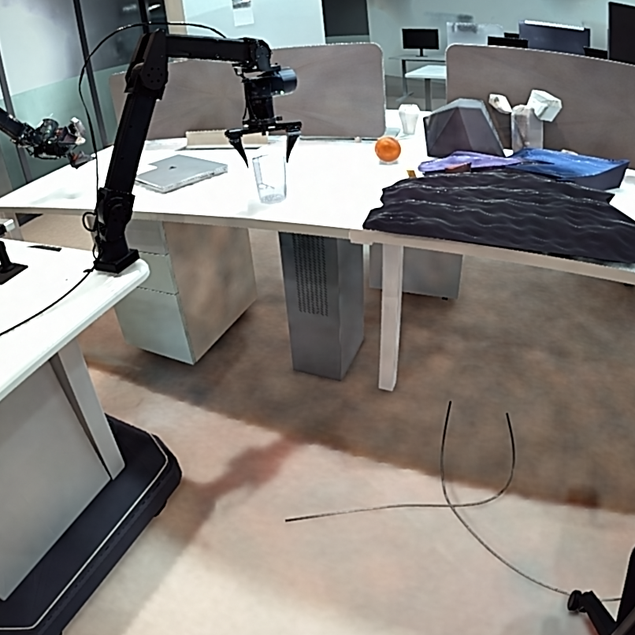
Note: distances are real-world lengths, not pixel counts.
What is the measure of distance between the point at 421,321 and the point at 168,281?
103.2 cm

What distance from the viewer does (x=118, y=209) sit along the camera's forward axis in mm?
757

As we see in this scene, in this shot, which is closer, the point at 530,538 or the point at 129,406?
the point at 530,538

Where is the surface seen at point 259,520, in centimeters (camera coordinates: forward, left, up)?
(117.1, 14.9, -55.8)

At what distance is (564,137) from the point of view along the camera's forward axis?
3.921ft

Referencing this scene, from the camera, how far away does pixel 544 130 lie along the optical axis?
121.1 centimetres

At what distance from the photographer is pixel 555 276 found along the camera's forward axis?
2.138 metres

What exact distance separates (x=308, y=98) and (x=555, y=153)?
32.42 inches

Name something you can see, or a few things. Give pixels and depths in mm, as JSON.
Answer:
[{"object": "computer tower", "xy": [327, 277], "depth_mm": 1395}, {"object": "clear container", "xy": [265, 174], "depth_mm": 977}, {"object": "white angular block", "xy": [549, 107], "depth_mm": 1060}]

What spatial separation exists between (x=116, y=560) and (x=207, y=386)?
749 mm

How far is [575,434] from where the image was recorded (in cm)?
132.6

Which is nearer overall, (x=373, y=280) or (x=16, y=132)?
(x=16, y=132)

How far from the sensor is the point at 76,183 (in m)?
1.403

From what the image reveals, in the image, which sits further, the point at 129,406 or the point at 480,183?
the point at 129,406

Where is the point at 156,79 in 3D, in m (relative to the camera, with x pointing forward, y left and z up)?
(0.702, 0.277, 0.423)

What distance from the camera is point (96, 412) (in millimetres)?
1000

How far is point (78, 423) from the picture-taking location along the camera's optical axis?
3.229ft

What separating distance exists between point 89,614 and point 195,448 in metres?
0.627
